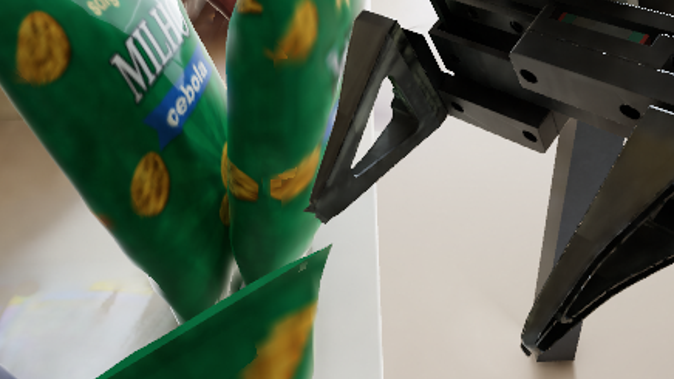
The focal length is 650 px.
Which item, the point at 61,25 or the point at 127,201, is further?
the point at 127,201

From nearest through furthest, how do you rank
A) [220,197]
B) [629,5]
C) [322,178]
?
[629,5]
[322,178]
[220,197]

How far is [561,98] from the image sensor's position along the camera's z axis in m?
0.212

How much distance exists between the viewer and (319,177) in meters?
0.249

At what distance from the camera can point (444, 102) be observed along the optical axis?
282mm

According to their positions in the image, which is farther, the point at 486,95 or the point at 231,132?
the point at 231,132

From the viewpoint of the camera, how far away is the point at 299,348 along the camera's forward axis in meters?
0.190

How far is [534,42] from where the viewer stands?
20.6cm

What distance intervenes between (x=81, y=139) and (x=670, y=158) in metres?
0.251

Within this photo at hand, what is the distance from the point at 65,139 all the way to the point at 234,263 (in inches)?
5.46

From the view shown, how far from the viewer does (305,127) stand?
326 millimetres

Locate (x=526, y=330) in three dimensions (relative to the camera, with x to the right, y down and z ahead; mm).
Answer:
(56, 41, 188)

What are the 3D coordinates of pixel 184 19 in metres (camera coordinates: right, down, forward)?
(-0.088, -0.098, 0.386)

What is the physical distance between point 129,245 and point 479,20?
0.707ft

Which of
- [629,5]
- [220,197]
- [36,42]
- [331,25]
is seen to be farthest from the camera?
[220,197]

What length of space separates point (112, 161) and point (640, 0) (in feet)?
0.786

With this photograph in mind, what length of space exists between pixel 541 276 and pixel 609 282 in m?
0.644

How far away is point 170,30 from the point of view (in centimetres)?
36.2

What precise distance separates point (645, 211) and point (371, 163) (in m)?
0.115

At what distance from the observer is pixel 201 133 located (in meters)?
0.373

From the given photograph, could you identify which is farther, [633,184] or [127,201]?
[127,201]

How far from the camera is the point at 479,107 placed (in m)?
0.262

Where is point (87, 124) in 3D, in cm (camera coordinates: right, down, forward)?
(-11.6, -3.0, 30.9)
